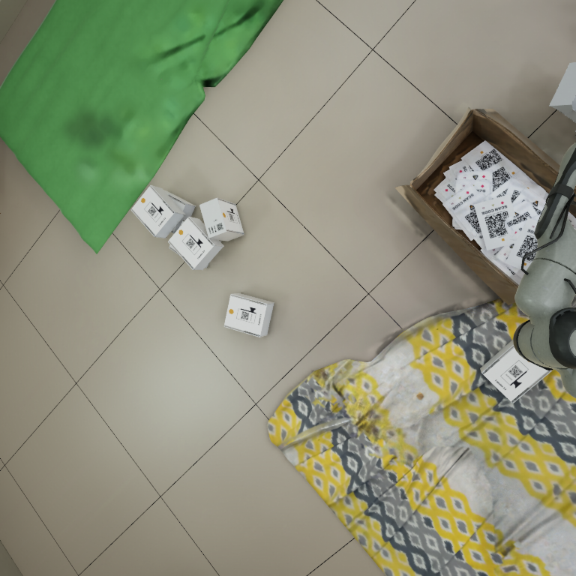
### Report the depth value at the surface at (181,362).
It's roughly 1.9m from the lens.

### How far from the camera would you say the qr code card at (496,209) is?
It's about 1.5m away.

### Say the depth of the box at (244,309).
1.7m from the camera.

### From this vantage point, how far off is the surface at (126,379)?
2.0m from the camera.

### Please tell me the depth of the surface at (496,270) as seen from the camera.
1.3m or so.

